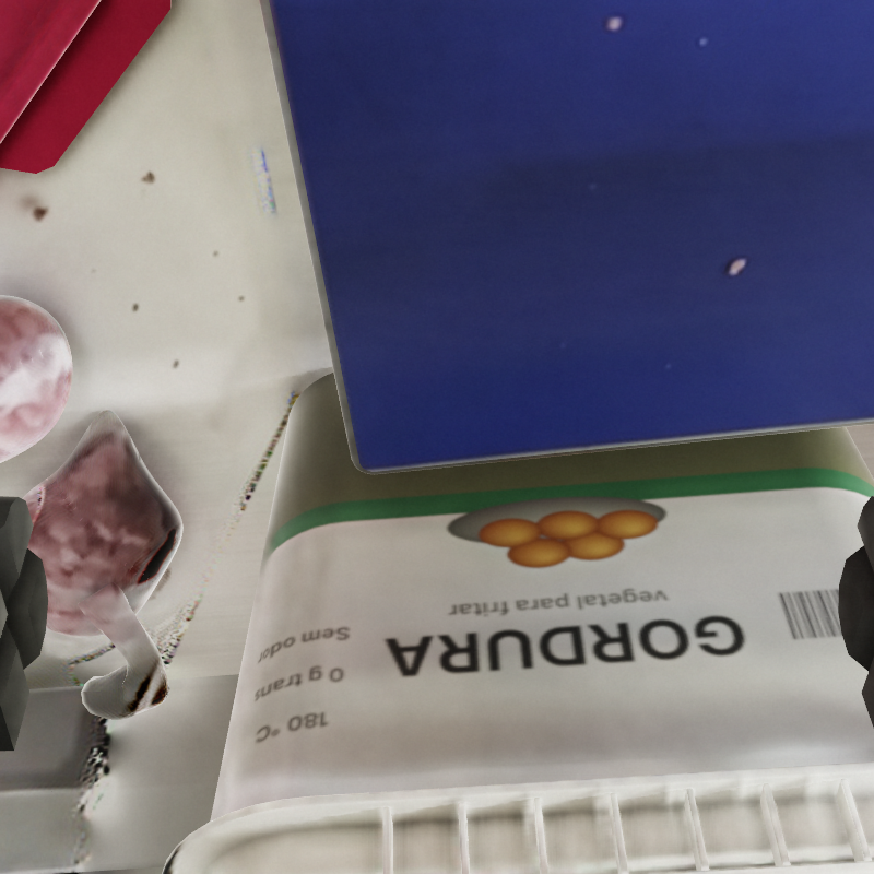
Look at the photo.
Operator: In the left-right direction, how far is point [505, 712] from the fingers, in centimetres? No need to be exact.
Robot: Right by 3 cm
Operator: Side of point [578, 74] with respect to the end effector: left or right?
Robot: Right
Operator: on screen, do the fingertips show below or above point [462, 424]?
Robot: Below
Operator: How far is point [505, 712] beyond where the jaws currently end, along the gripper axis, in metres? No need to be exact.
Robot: 0.18 m
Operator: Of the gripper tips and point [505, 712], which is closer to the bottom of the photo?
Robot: Point [505, 712]
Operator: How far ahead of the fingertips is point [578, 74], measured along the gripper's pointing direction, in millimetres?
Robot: 265 mm
